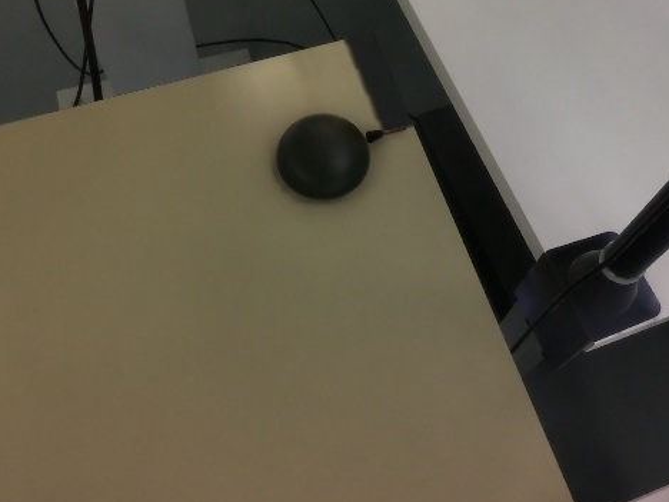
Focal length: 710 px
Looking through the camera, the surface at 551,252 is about 55.7 cm away.
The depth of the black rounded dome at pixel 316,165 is 62.7 cm.
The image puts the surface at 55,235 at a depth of 62.7 cm.
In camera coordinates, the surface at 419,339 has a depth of 59.5 cm.
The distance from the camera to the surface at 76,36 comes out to 158.7 cm.
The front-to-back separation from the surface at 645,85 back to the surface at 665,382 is 66.9 cm.
